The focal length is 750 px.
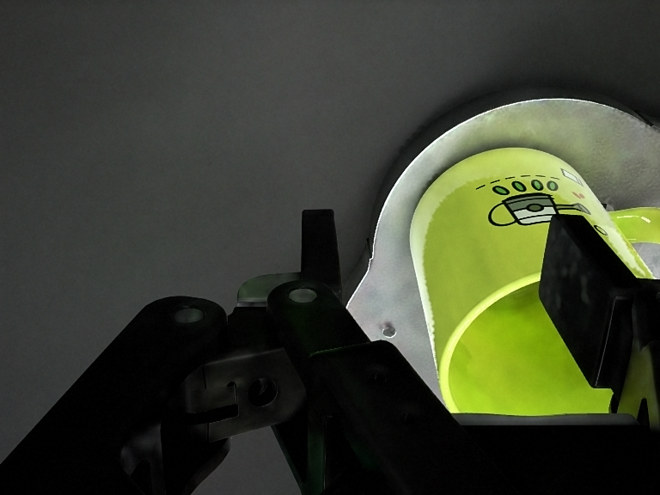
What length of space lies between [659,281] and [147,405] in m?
0.100

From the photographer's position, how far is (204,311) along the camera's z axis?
119 millimetres

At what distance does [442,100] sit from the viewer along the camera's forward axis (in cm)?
33.2

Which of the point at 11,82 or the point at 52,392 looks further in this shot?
the point at 52,392

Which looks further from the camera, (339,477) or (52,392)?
(52,392)

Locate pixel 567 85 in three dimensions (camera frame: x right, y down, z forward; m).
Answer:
(0.104, -0.071, 0.330)

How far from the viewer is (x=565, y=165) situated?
1.042 ft

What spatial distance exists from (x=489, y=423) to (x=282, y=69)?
24.6cm

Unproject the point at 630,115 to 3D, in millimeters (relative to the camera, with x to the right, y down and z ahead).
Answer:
(127, -56, 318)

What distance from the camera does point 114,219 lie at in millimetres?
358

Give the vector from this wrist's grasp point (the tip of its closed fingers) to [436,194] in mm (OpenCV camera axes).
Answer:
(20, -22, 145)

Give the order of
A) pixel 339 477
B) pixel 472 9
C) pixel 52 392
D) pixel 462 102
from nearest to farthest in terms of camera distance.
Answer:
pixel 339 477 < pixel 472 9 < pixel 462 102 < pixel 52 392

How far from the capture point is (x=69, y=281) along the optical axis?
37.6 cm

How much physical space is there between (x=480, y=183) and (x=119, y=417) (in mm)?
228

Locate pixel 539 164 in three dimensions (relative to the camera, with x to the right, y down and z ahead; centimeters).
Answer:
(8.5, -3.4, 30.6)

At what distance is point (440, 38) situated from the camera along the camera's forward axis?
1.041ft

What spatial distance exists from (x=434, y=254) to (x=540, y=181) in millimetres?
50

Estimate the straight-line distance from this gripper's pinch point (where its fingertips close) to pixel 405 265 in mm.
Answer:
181

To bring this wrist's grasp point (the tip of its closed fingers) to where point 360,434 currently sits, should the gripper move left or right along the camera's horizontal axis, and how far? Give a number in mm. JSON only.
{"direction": "left", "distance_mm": 21}

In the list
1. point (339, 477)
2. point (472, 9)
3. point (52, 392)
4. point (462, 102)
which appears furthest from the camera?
point (52, 392)

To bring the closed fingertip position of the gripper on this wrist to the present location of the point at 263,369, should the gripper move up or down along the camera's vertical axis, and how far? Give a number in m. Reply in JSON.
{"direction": "down", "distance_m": 0.020}

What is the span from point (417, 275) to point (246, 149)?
3.79 inches

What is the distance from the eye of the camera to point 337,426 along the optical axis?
103mm

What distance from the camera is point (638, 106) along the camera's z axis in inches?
13.26

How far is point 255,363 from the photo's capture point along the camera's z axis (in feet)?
0.396

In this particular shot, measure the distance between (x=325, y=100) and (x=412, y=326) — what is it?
121 millimetres
